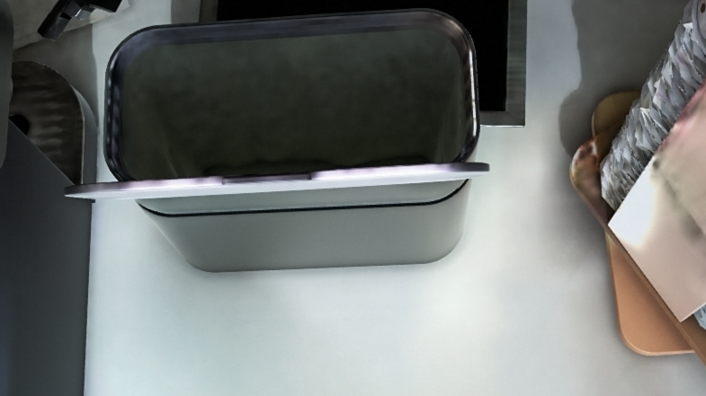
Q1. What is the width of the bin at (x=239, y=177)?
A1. ~9.6 inches.

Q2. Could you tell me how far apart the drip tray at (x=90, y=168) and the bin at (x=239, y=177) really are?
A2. ~14.8 inches.

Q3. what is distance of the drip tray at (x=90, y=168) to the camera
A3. ~35.4 inches.

